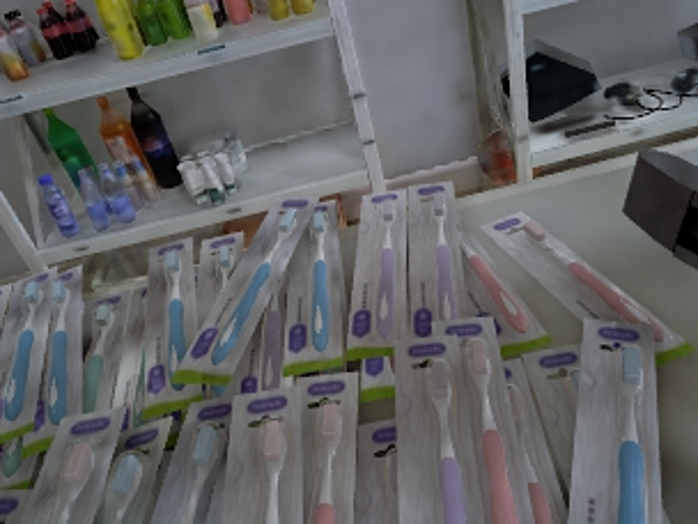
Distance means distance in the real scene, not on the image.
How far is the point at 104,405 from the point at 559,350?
1.160 feet

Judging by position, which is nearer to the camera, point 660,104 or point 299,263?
point 299,263

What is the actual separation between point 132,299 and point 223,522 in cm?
34.5

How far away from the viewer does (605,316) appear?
466mm

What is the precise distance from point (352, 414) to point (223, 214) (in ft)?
5.749

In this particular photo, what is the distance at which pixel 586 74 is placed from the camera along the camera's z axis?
213.1 centimetres

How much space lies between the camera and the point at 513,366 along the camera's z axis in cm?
44.5

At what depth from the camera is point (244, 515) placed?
352 millimetres

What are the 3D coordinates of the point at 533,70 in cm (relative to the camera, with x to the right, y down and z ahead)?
(63.3, -65.3, 218.1)

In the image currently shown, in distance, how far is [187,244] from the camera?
65.4cm

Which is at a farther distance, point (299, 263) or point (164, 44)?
point (164, 44)

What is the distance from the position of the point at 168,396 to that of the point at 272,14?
168.7 cm

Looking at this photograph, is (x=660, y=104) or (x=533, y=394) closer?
(x=533, y=394)

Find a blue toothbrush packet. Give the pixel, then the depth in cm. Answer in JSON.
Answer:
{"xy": [623, 396], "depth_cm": 36.7}

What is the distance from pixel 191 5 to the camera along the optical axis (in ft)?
6.117

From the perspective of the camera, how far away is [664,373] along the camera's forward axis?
1.340ft

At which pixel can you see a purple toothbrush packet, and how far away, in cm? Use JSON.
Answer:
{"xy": [432, 414], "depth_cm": 38.4}

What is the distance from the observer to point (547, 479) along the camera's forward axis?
36.3 cm

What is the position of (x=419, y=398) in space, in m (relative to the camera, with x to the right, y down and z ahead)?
(0.045, 0.088, 0.408)
